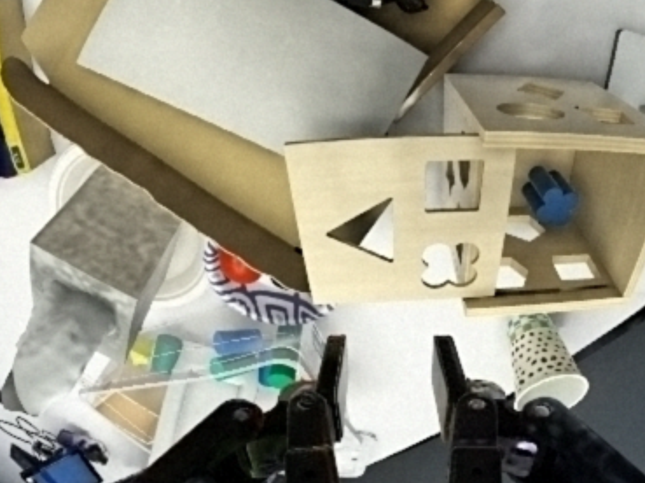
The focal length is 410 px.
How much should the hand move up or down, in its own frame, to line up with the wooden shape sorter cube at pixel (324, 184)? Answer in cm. It's 5.1 centimetres up.
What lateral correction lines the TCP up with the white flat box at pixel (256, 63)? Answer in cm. I'd say 9.0 centimetres left.
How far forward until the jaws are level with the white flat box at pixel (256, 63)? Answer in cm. About 14.3 centimetres, forward only.
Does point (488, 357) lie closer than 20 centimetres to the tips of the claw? no
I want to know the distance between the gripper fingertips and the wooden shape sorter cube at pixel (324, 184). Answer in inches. That's about 4.7 inches.
